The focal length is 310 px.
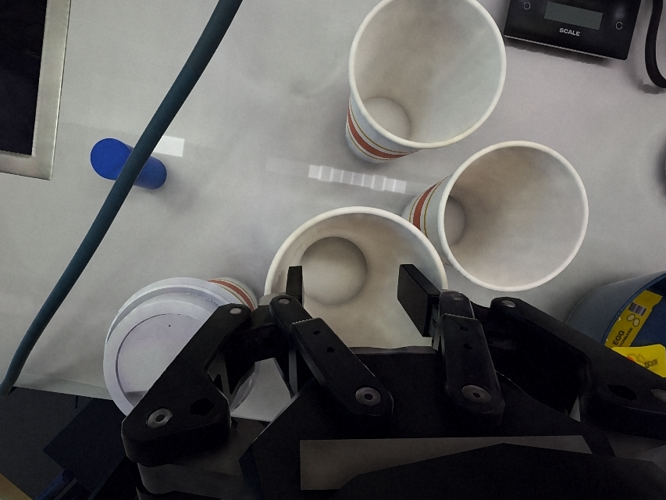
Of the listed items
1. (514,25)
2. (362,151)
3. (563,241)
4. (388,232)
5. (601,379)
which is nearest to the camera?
(601,379)

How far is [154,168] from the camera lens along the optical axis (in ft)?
0.806

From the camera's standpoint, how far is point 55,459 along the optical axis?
95.6cm

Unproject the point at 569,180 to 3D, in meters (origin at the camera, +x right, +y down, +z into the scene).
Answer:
(0.139, -0.041, 0.195)

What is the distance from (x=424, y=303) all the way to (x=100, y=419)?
1.287 metres

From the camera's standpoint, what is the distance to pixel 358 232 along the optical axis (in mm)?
209

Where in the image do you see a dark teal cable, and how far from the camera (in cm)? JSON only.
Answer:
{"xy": [129, 173], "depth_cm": 16.2}

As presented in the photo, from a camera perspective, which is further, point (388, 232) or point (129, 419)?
point (388, 232)

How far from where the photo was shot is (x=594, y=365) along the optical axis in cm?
9.2

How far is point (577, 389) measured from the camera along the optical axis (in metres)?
0.106

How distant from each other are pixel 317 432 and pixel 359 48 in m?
0.195

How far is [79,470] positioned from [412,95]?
4.786 feet

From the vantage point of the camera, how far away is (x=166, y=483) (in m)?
0.068

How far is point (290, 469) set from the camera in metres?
0.061

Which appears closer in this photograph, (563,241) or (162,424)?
(162,424)

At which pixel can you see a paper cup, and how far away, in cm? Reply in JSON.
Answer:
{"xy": [414, 96], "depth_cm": 26.3}

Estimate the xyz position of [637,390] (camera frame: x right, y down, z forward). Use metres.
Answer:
(0.076, 0.035, 0.084)

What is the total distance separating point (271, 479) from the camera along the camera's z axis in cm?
5.9

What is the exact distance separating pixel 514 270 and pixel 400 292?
3.78 inches
